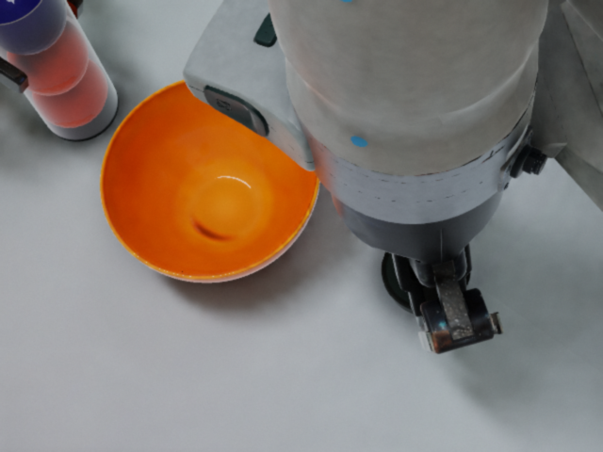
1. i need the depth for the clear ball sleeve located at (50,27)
approximately 58.2 centimeters
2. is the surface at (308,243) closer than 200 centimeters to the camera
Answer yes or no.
yes
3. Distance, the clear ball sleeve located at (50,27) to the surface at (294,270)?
approximately 18.1 centimeters
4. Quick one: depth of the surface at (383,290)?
approximately 63.2 centimeters
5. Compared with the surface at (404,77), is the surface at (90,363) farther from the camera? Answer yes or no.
yes
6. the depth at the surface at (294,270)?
approximately 64.2 centimeters
